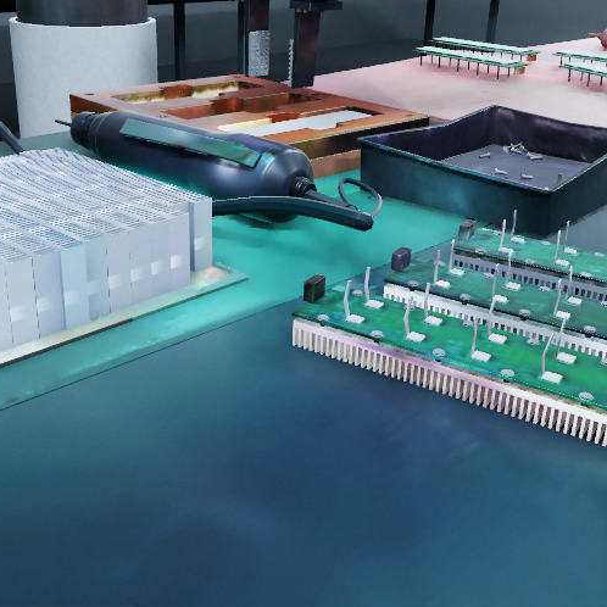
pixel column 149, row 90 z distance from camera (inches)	33.8
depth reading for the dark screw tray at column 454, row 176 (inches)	24.7
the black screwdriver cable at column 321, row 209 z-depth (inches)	19.7
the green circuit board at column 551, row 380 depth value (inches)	14.5
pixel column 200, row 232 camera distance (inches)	19.6
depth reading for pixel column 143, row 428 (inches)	14.0
